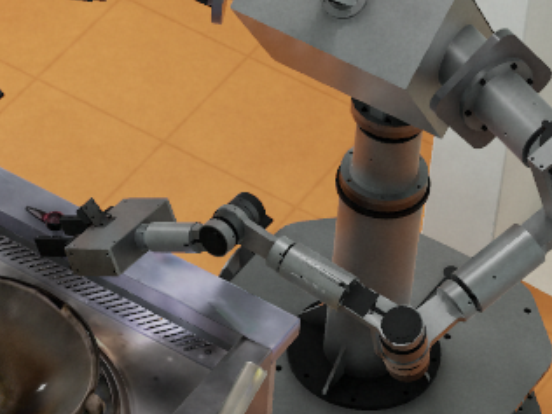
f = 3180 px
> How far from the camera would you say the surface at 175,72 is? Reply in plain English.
It's 6.04 metres away.
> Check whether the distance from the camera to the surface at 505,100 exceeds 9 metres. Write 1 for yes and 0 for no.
0
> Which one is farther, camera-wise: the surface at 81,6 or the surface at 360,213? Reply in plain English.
The surface at 81,6, it's more distant.
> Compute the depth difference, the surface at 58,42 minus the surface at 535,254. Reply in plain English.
The surface at 58,42 is 1.78 metres farther back.
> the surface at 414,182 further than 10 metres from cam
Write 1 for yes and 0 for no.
0
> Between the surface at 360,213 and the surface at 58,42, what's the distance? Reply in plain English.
That's roughly 1.39 metres.
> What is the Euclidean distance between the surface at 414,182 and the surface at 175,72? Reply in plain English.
They're about 1.28 metres apart.
